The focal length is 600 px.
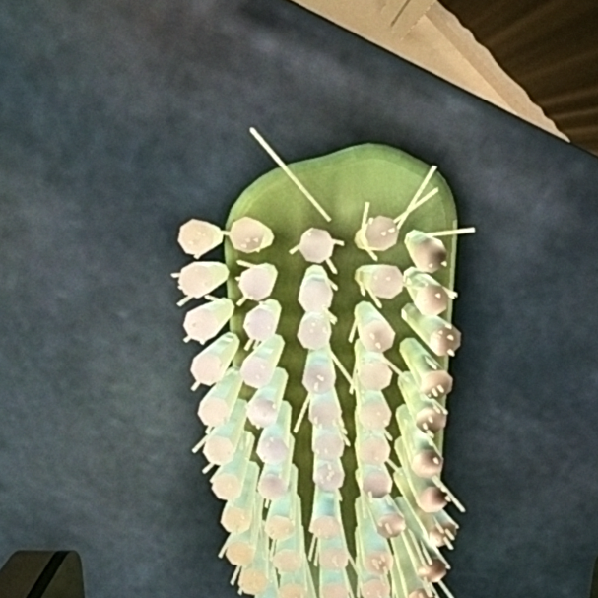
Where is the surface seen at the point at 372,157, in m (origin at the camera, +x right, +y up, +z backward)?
(0.010, 0.019, -0.081)

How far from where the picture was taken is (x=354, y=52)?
85 mm

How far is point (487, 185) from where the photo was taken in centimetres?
8.9

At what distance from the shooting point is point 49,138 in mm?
87

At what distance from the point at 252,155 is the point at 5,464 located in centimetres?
6.5

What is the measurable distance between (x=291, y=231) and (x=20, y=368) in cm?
4.9

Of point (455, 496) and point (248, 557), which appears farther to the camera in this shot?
point (455, 496)

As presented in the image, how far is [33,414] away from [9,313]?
0.017m

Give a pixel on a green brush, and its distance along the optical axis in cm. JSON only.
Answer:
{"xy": [365, 354], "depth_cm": 7.6}

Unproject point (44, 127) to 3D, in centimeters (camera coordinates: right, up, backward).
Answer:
(-3.7, 2.5, -8.6)

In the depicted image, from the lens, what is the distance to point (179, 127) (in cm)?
8.7

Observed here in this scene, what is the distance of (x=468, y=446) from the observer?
0.098m

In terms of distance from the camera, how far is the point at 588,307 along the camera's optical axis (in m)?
0.093

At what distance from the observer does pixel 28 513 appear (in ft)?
0.327

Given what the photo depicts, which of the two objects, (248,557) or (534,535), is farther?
(534,535)

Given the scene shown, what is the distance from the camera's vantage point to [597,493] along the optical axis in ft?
0.329

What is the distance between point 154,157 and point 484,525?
3.18 inches

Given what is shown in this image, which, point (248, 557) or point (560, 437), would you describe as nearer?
point (248, 557)
